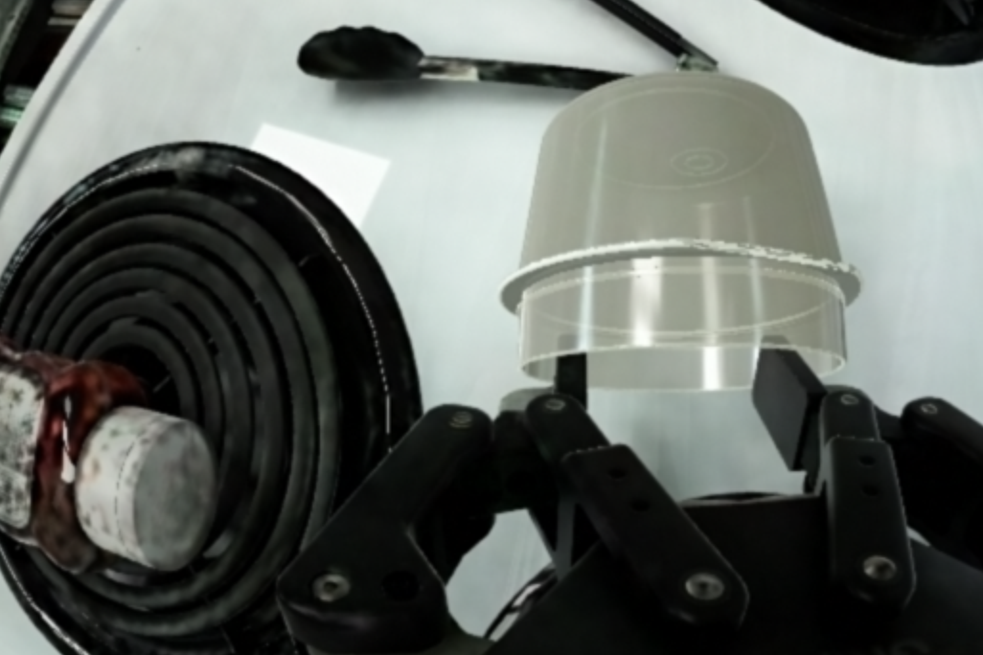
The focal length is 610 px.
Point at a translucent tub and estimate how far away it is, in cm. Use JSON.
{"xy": [662, 180], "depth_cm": 12.3}
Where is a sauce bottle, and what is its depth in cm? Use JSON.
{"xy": [14, 451], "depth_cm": 14.3}
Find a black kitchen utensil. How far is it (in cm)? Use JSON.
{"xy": [403, 56], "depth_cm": 21.7}
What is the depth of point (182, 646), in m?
0.186
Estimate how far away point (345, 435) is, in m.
0.222
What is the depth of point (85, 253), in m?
0.215
